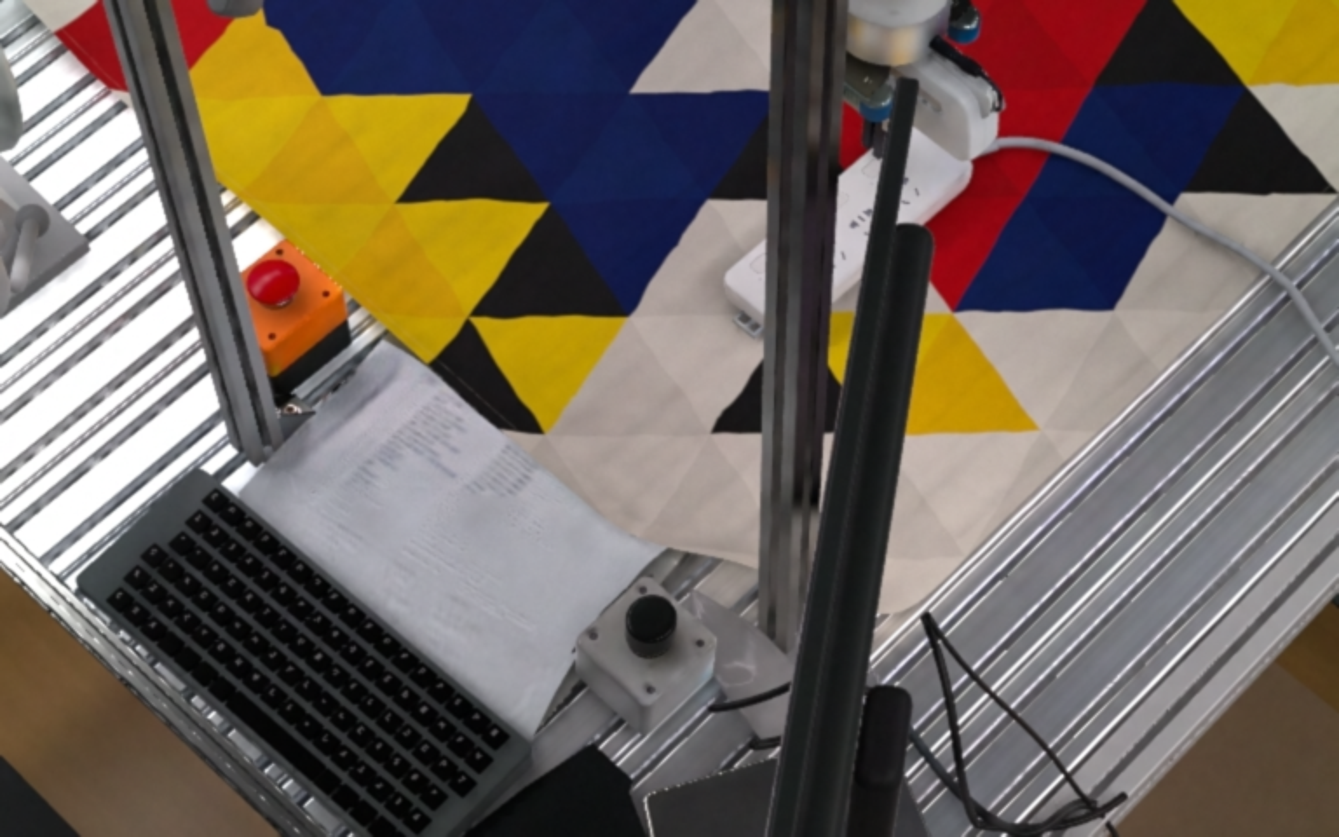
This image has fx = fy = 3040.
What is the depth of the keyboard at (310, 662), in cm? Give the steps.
Real span ≈ 13.1 cm
Endpoints: (246, 739), (362, 601)
Span in pixels = √((362 − 246)² + (739 − 601)²) = 180 px
Depth = focal length × real span / span in pixels = 3040 × 13.1 / 180 = 221.2 cm
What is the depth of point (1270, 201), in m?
2.409
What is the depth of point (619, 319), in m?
2.359
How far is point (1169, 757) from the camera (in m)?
2.172
